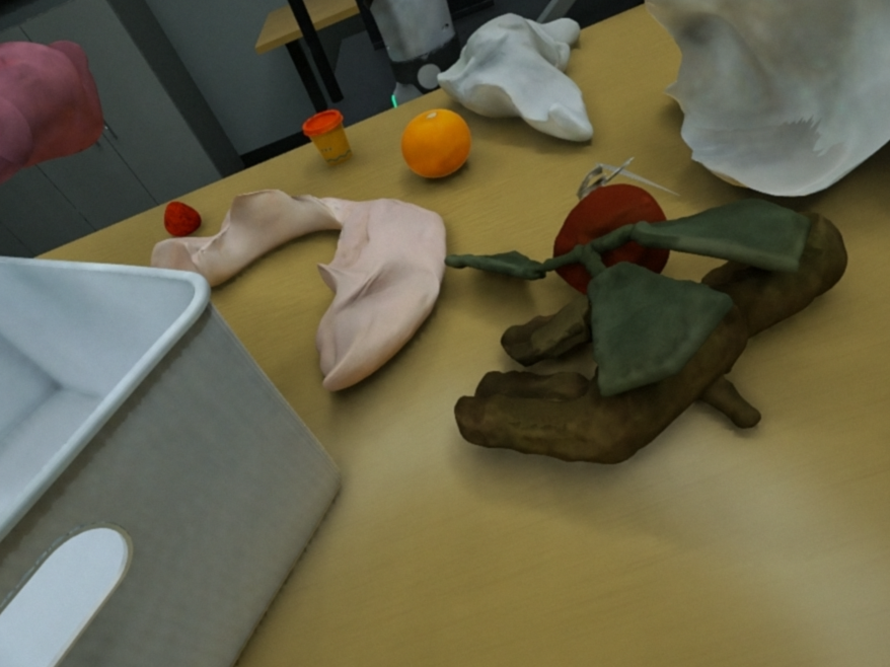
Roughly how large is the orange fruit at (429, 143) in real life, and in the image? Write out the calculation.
True size ≈ 7.2 cm
Endpoints: (401, 143), (471, 143)
Size in the image = 471 - 401 = 70 px
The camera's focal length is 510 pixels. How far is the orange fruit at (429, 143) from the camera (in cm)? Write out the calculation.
Depth = focal length × true size / size in the image = 510 × 7.2 / 70 = 52.5 cm
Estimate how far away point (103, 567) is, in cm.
32.3
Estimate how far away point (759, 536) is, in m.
0.224
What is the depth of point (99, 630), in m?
0.188
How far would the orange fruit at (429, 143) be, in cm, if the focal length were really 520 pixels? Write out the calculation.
Depth = focal length × true size / size in the image = 520 × 7.2 / 70 = 53.5 cm
